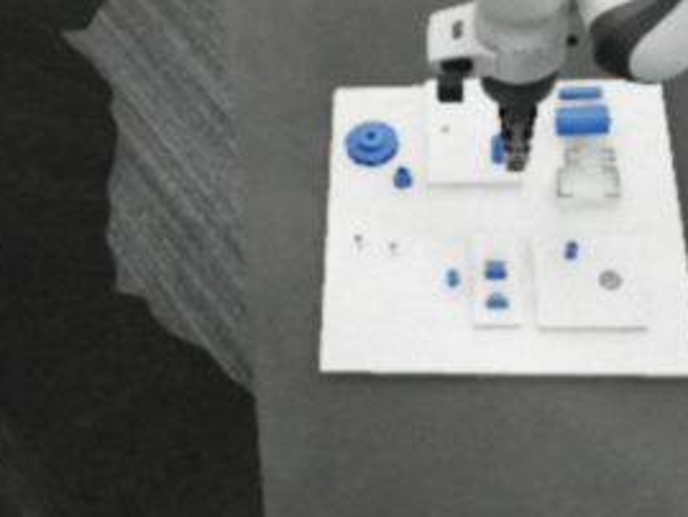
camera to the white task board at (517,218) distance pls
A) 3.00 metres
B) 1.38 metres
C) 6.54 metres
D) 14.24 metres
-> B
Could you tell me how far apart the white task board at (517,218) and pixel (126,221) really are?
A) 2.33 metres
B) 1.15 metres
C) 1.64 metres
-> B
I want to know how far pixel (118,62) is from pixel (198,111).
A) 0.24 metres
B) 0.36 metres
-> A
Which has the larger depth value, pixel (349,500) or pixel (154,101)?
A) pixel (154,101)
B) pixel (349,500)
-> A
